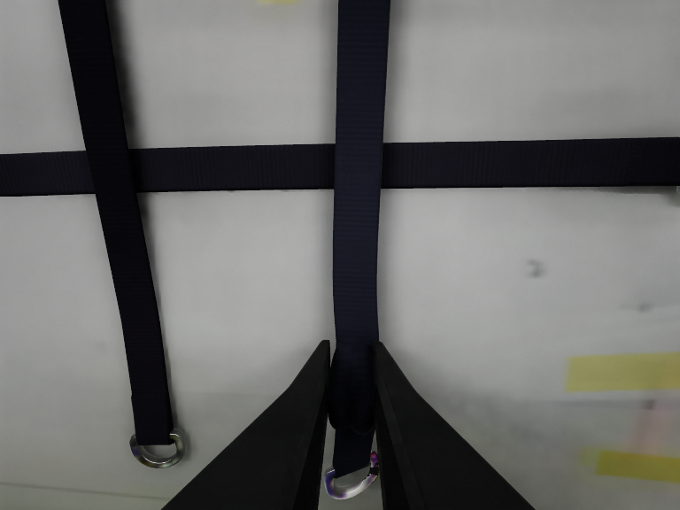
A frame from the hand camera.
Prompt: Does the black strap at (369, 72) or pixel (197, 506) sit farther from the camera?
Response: the black strap at (369, 72)

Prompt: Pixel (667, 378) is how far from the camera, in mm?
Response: ~114 mm

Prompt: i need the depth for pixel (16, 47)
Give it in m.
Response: ~0.101 m

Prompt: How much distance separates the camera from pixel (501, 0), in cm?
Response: ~9.1 cm

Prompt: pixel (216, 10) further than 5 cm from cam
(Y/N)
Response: Y

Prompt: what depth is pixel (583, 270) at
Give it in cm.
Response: ~10.7 cm

